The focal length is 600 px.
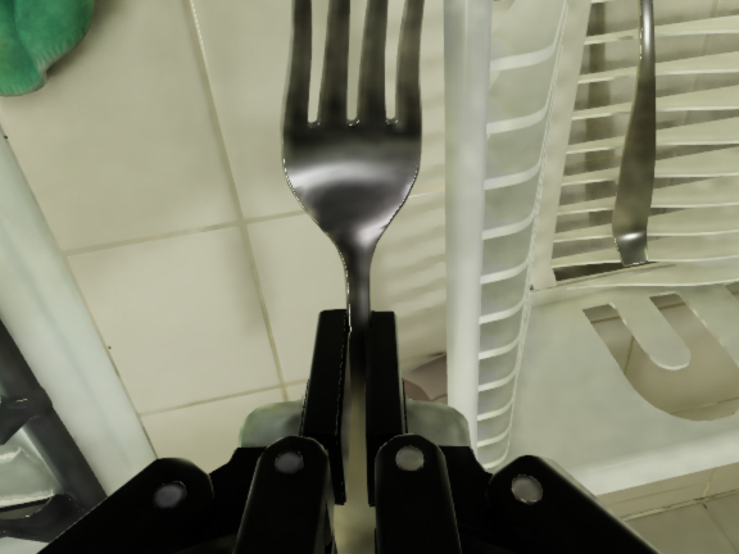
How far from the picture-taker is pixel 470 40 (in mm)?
135

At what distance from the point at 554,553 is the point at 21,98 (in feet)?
0.785

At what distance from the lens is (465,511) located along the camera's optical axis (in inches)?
3.78

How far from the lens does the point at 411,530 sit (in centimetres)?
8.7

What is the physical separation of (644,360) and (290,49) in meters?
0.371

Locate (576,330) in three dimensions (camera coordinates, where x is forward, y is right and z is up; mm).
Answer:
(307, 107, -27)

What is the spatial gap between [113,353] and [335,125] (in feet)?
0.791

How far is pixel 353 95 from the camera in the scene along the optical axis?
25.3cm

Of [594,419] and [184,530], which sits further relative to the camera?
[594,419]

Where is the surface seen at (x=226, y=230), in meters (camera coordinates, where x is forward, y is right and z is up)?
(0.279, -0.066, 0.022)

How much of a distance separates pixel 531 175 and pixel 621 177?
0.420ft

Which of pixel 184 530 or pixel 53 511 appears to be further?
pixel 53 511

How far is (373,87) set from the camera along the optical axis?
10.6 centimetres

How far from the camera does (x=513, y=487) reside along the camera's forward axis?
0.305ft

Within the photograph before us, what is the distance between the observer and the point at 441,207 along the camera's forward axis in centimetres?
29.5

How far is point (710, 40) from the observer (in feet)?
0.889

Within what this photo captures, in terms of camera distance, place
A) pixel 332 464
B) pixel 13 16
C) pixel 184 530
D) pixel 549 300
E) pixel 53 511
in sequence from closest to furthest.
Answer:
1. pixel 184 530
2. pixel 332 464
3. pixel 13 16
4. pixel 549 300
5. pixel 53 511
